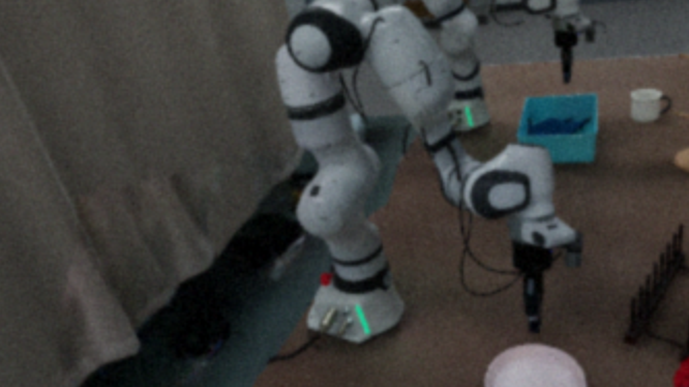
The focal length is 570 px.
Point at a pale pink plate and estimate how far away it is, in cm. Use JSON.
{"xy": [528, 381], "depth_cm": 109.3}
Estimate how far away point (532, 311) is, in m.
1.072
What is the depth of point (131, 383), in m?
2.317
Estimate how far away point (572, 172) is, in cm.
174.2
